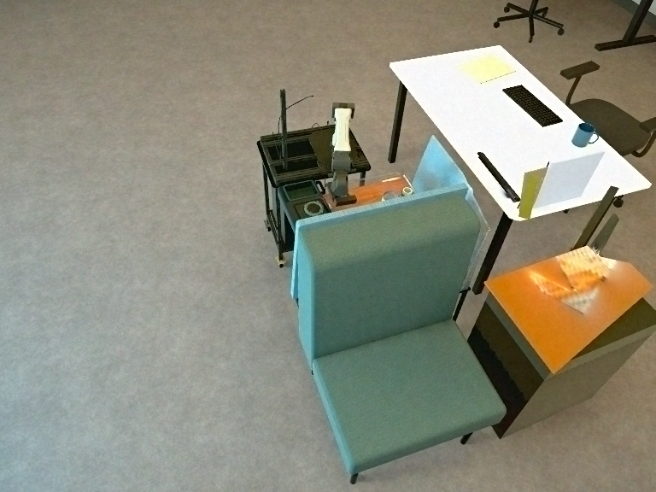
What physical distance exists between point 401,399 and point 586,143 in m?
1.586

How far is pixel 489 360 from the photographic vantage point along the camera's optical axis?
2.252 meters

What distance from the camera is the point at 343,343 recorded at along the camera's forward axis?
2.145m

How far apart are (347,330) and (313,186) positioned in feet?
2.244

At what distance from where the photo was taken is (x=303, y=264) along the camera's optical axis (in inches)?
72.81

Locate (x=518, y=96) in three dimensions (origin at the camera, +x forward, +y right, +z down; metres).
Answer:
(2.863, 1.039, -0.815)

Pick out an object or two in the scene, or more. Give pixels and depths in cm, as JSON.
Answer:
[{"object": "blue mug", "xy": [583, 133], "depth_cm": 255.1}, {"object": "computer keyboard", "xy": [516, 94], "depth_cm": 287.2}]

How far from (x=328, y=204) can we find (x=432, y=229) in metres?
0.583

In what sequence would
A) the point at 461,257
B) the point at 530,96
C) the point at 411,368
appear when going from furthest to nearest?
1. the point at 530,96
2. the point at 411,368
3. the point at 461,257

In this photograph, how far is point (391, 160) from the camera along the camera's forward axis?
3.573 metres

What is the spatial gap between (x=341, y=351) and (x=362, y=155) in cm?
98.4

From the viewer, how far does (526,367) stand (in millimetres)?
2008

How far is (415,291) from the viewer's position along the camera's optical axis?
204.8cm

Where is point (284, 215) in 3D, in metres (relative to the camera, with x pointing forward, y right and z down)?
(2.675, -0.220, -0.155)

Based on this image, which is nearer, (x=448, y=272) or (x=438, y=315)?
(x=448, y=272)

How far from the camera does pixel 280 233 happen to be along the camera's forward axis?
2735 mm

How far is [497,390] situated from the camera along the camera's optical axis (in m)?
2.262

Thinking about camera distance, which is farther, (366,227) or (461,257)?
(461,257)
